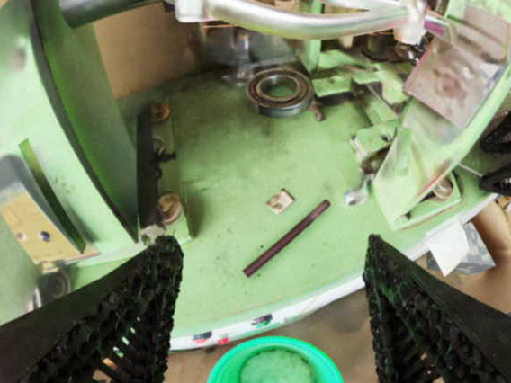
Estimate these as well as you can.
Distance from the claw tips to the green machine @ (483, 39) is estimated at 0.130 metres.
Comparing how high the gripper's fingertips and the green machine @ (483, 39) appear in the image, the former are lower.
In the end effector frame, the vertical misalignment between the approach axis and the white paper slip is 0.110 metres down.
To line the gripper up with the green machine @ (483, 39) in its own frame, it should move 0.095 metres right and 0.081 metres up.
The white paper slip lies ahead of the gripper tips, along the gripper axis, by 0.090 metres.
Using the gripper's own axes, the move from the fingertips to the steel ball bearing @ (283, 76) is 0.009 metres right, 0.015 metres up and 0.261 metres forward.
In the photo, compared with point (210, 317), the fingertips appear higher.
